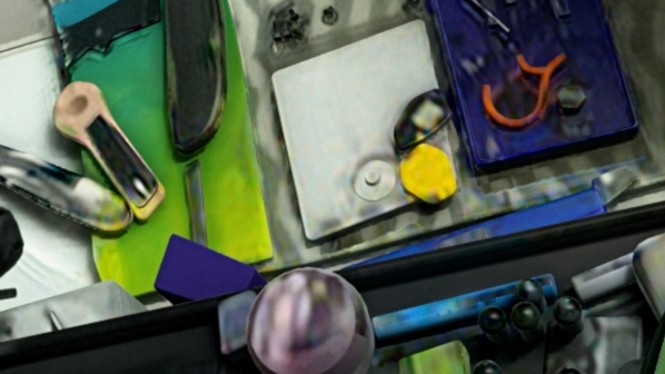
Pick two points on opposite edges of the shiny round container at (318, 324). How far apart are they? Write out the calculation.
Real size: about 3.9 cm
Edge pixels: (249, 349), (370, 319)
Apparent size = sqrt((370 - 249)^2 + (349 - 319)^2) = 125 px
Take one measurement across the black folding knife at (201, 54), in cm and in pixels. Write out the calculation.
Real size: about 2.6 cm
Edge pixels: (167, 56), (226, 54)
Apparent size = sqrt((226 - 167)^2 + (56 - 54)^2) = 59 px
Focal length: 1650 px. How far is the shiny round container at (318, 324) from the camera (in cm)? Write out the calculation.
Depth = focal length * real size / apparent size = 1650 * 3.9 / 125 = 51.5 cm
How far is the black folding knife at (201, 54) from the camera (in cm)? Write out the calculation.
Depth = focal length * real size / apparent size = 1650 * 2.6 / 59 = 72.7 cm
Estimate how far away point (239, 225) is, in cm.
67.9
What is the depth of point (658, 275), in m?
0.515
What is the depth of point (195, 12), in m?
0.717
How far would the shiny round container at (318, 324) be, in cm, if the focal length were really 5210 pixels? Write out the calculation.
Depth = focal length * real size / apparent size = 5210 * 3.9 / 125 = 162.6 cm
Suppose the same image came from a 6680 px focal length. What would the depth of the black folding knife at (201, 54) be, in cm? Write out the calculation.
Depth = focal length * real size / apparent size = 6680 * 2.6 / 59 = 294.4 cm
